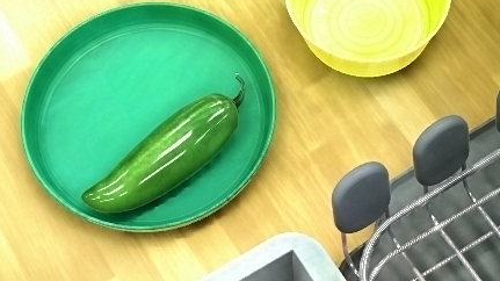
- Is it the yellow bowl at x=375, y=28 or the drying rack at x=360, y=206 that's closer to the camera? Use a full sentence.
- Looking at the yellow bowl at x=375, y=28 and the drying rack at x=360, y=206, what sits nearer the lens is the drying rack.
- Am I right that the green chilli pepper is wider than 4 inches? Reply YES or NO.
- NO.
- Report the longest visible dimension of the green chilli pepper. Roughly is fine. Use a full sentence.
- End to end, the green chilli pepper spans about 5 inches.
